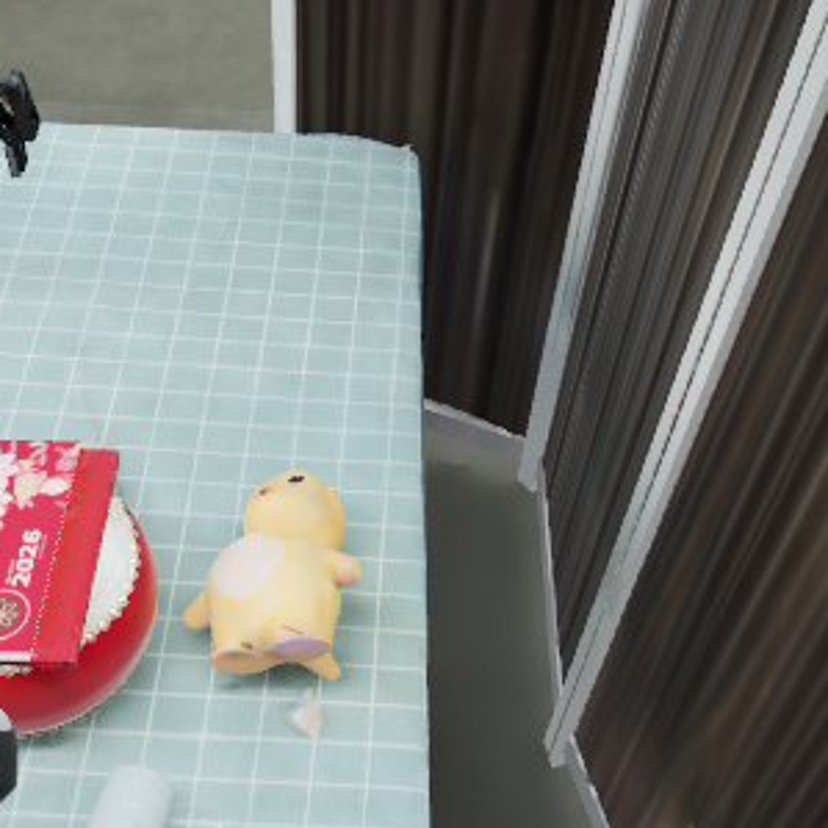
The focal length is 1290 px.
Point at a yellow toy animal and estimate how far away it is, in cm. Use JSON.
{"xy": [292, 524], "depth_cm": 116.6}
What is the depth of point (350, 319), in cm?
144.8
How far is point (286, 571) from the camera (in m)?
1.112
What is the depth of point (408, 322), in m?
1.452
